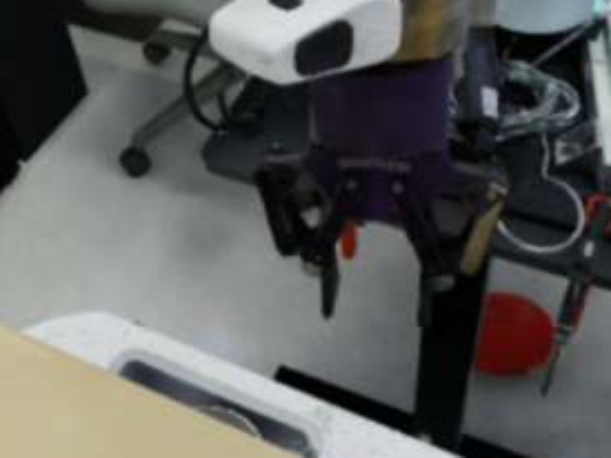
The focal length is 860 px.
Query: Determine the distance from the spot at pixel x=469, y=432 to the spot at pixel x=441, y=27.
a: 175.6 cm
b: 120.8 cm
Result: b
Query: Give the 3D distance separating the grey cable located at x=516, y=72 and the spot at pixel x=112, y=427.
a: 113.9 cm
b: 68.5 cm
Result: b
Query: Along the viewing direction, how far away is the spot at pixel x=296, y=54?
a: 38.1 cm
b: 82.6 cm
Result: a
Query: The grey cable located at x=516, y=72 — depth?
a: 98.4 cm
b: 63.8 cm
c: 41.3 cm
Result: a
